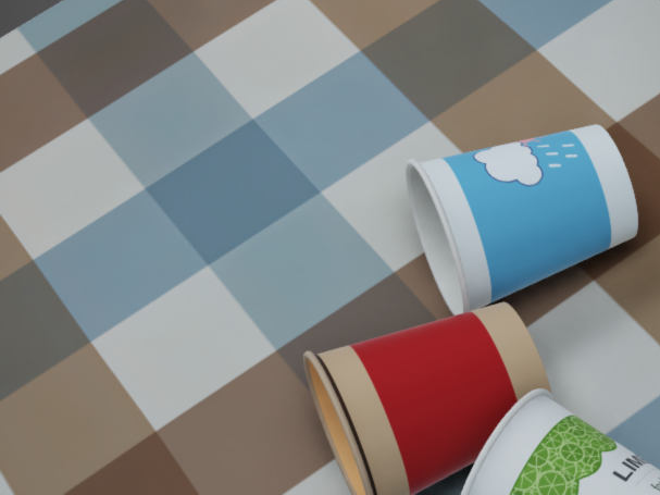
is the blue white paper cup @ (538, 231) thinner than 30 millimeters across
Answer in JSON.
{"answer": false}

